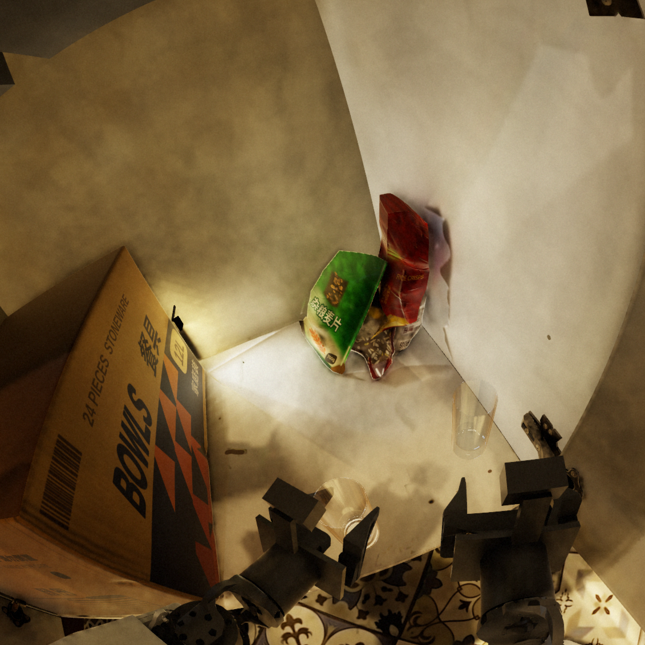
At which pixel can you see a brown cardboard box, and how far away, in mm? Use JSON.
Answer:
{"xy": [111, 425], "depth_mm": 345}

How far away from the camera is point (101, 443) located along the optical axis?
0.313 m

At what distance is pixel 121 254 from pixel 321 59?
0.495m

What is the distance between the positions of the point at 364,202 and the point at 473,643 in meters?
0.805

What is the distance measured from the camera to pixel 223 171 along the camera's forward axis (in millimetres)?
584

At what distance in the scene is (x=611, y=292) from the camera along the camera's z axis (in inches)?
7.85

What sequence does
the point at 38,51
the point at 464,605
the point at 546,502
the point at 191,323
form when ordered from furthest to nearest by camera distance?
the point at 191,323 → the point at 464,605 → the point at 38,51 → the point at 546,502

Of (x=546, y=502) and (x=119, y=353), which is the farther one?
(x=119, y=353)

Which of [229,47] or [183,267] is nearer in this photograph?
[229,47]

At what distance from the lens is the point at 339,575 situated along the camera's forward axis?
0.819 ft

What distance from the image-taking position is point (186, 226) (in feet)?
2.045

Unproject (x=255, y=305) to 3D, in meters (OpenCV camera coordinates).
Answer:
(-0.148, -0.037, 0.769)

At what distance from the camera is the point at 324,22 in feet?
1.492

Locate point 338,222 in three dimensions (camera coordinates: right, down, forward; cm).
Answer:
(3.3, -20.6, 70.6)

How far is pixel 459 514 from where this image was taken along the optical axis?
239 mm

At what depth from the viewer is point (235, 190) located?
61.0 cm

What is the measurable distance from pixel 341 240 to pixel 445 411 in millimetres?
405

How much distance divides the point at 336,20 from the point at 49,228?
2.108ft

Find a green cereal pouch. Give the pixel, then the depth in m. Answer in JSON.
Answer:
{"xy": [346, 306], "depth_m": 0.638}
